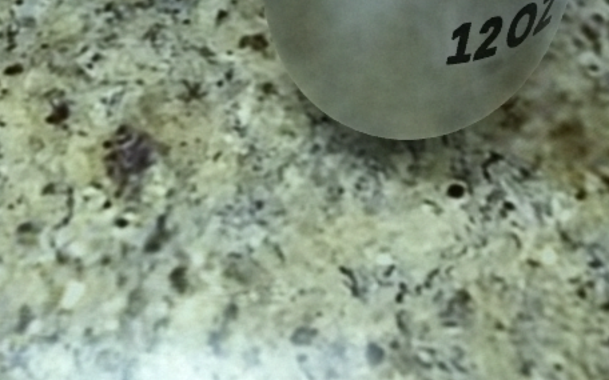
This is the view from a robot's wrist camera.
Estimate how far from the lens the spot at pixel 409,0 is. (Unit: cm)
15.2 cm
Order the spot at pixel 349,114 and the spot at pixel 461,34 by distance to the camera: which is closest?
the spot at pixel 461,34
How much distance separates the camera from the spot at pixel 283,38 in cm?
19.0 cm
